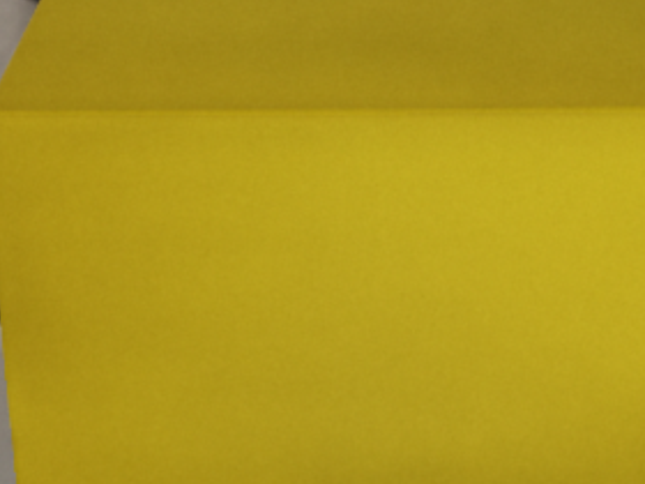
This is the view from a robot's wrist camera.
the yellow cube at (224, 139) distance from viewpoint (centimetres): 17
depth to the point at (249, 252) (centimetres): 18
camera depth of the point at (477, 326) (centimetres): 18
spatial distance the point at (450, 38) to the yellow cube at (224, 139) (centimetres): 3
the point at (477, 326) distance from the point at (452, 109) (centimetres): 2
